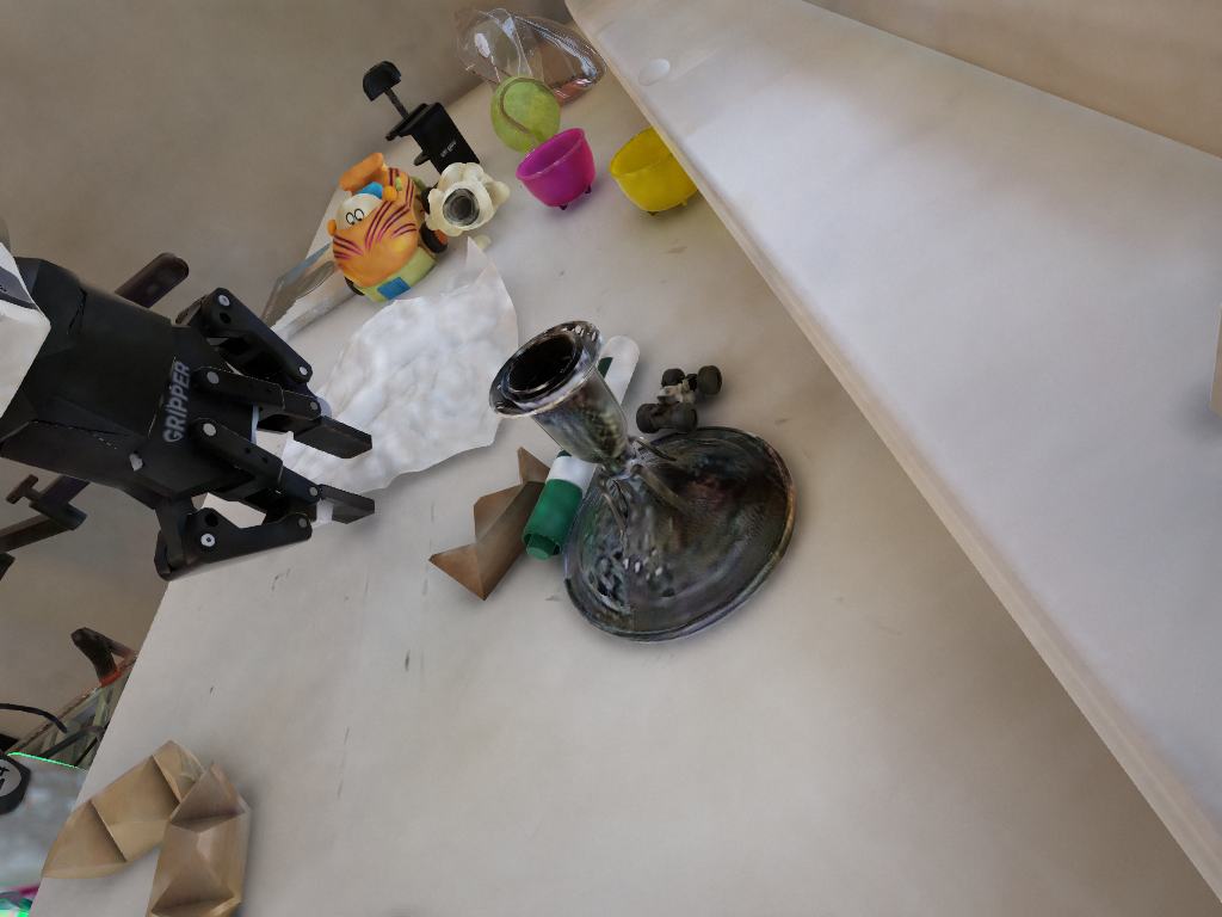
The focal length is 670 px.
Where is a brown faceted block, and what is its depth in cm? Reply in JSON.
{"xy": [84, 855], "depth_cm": 28.2}
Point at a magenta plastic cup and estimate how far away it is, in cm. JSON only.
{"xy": [569, 159], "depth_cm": 47.9}
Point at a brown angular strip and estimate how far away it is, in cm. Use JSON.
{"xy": [210, 872], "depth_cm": 24.4}
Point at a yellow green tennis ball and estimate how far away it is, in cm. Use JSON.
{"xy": [513, 111], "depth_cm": 58.6}
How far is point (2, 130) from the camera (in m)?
0.914
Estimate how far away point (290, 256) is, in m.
1.078
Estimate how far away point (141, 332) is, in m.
0.244
